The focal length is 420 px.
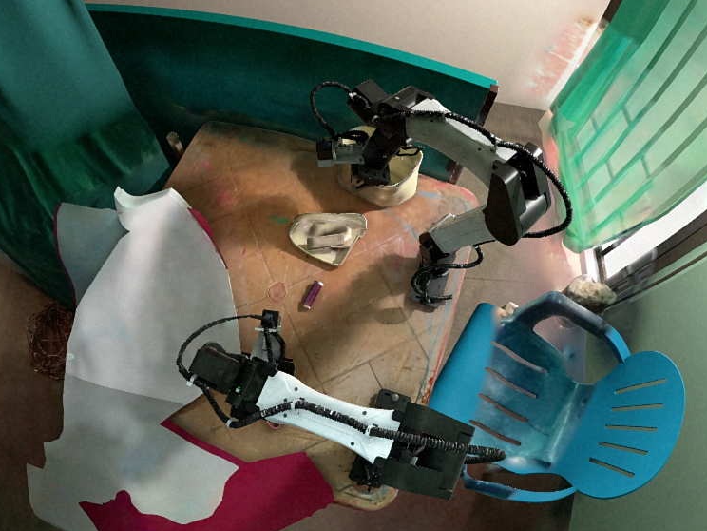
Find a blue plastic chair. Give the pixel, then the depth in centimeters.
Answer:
(576, 436), 103.9 centimeters

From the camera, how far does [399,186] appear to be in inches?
35.81

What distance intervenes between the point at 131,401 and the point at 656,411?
1229mm

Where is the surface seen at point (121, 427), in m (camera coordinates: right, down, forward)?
(-0.481, 0.346, 0.752)

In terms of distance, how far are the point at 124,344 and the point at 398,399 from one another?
608 millimetres

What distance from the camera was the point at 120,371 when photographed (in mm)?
821

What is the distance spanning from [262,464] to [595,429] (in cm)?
88.0

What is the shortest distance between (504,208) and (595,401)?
0.850m

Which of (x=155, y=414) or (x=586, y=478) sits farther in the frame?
(x=586, y=478)

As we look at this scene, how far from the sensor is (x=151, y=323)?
0.854 metres

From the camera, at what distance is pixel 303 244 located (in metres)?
0.963

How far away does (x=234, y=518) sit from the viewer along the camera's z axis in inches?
27.14

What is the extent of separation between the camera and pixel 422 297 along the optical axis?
914mm

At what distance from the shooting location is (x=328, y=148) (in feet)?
2.508

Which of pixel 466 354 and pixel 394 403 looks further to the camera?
pixel 466 354

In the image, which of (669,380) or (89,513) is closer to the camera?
(89,513)

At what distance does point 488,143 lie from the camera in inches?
22.08

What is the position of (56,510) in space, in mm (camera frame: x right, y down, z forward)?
(-639, 548, 659)
